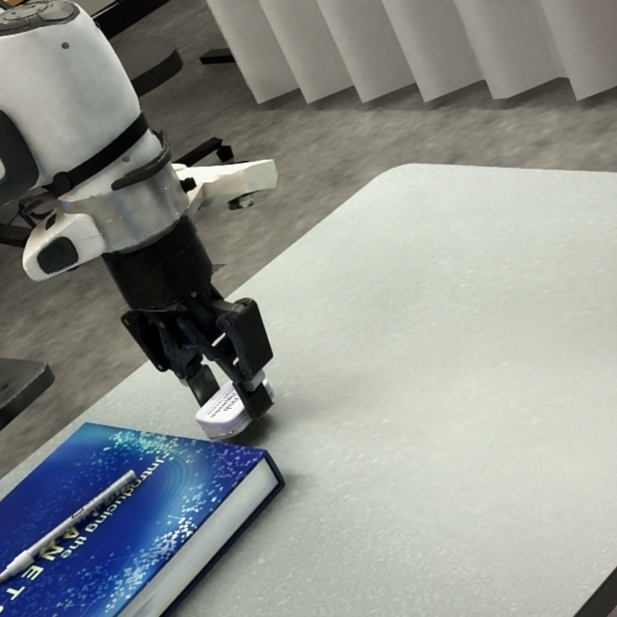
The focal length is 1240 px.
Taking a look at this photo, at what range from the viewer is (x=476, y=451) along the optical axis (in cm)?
85.7

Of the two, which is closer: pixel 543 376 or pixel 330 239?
pixel 543 376

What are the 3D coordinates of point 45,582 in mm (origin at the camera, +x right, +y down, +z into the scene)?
(-188, 196, 884)

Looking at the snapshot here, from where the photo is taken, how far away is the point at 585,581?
27.93 inches

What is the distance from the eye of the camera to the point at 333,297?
1.15 m

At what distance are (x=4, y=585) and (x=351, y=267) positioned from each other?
456 mm

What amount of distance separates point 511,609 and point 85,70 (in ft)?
1.49

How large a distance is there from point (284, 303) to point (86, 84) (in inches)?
15.25

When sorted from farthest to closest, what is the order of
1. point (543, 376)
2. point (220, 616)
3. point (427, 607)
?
point (543, 376) > point (220, 616) > point (427, 607)

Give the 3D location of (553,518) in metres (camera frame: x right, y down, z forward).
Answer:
(0.152, 0.130, 0.766)

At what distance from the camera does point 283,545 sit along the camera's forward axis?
862 millimetres

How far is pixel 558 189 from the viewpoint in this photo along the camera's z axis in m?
1.14

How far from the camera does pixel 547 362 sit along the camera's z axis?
911mm

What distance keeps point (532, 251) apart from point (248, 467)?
0.33m

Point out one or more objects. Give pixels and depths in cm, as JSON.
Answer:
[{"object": "small white tin", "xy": [227, 408], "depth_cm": 99.3}, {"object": "dry erase marker", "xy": [101, 497], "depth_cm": 93.6}]

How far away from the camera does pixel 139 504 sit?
920 millimetres

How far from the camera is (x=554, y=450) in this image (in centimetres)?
82.1

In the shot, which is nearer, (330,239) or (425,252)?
(425,252)
